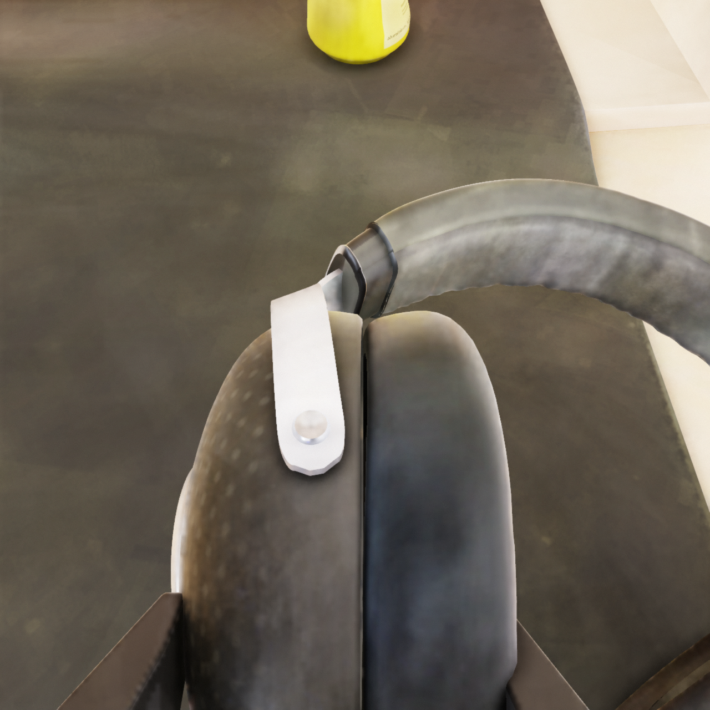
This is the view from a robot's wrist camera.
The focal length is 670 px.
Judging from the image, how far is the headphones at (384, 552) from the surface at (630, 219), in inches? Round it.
7
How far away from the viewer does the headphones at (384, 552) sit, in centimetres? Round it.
10
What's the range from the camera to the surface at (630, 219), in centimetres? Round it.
23
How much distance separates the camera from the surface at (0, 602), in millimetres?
259
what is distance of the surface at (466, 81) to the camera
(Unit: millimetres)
397
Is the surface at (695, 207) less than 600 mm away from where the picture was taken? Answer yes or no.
Yes.
